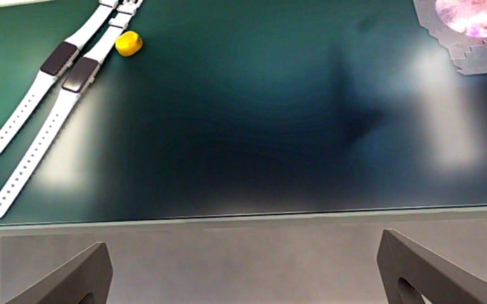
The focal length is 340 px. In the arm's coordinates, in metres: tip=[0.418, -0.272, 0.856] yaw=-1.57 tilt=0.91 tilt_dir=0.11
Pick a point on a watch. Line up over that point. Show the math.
Watch: at (14, 185)
Where the gripper would land: (287, 288)
Offset right in the image ≈ -0.231 m
Offset up in the image ≈ 0.081 m
Image right, in the arm's axes = (cos(yaw), sin(yaw)) = (cos(-1.57), sin(-1.57)) = (0.001, -1.000)
Image up, in the arm's axes = (-sin(yaw), cos(yaw)) = (1.000, 0.001)
Move = offset right × image right + offset up × image up = -0.231 × (0.001, -1.000) + 0.081 × (1.000, 0.001) = (0.081, 0.231) m
New position = tip + move = (0.418, -0.272) + (0.081, 0.231) = (0.499, -0.041) m
Distance to move = √(0.081² + 0.231²) = 0.245 m
Lined up to begin with (within 0.02 m)? 0.245 ≥ 0.02, so no
